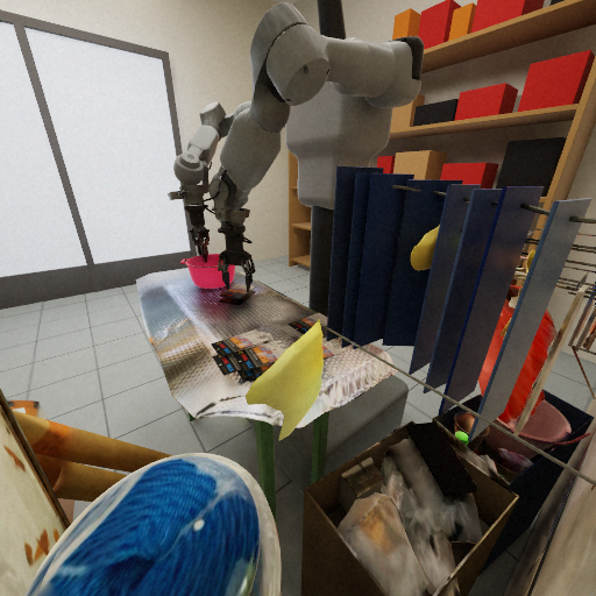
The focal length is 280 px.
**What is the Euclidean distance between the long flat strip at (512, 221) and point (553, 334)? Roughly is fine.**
65 centimetres

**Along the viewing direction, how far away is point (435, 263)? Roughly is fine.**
29 centimetres

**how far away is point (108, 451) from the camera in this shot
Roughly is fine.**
82 centimetres

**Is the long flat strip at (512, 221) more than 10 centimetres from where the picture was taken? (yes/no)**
yes

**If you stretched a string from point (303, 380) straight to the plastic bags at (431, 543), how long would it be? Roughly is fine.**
46 centimetres

